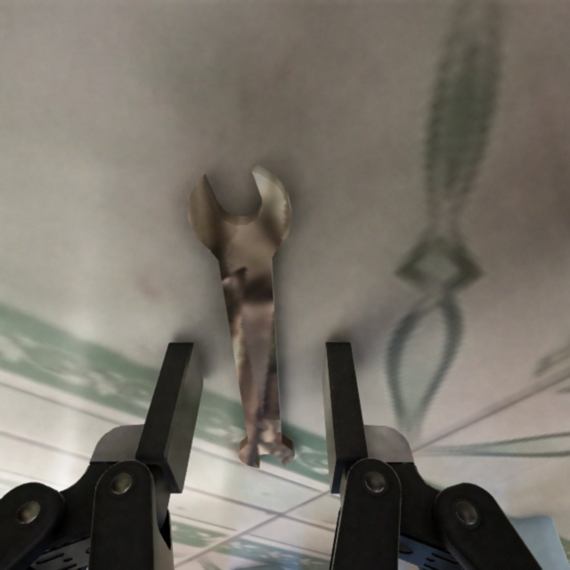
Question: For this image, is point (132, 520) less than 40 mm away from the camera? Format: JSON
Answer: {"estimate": false}

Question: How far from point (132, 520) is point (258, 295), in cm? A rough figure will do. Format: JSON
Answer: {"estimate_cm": 6}

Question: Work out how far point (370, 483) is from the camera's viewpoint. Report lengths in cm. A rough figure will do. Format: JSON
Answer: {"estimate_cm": 9}

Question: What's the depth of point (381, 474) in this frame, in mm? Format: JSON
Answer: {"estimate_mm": 88}

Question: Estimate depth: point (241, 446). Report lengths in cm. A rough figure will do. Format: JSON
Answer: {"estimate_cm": 16}

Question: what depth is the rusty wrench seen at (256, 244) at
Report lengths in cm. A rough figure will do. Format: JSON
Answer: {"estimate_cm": 9}

